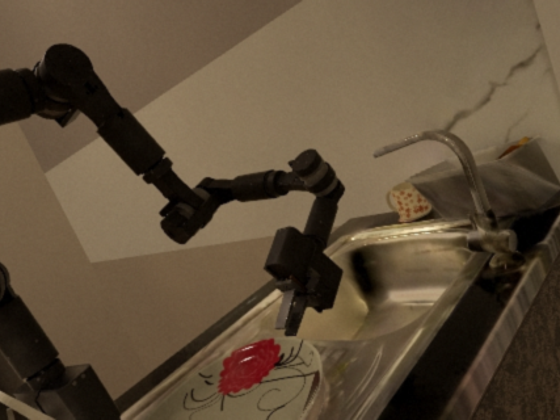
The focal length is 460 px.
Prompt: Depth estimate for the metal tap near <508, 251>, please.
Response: About 28.0 inches

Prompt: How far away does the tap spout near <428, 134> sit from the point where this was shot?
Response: About 28.4 inches

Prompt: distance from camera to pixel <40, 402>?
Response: About 22.0 inches

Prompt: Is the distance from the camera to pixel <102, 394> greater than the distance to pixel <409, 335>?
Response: No

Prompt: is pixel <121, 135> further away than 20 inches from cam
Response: Yes

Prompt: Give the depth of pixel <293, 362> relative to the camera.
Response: About 26.2 inches

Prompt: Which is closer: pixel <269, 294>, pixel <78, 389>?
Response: Pixel <78, 389>

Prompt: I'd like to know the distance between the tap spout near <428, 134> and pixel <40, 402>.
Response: About 25.5 inches

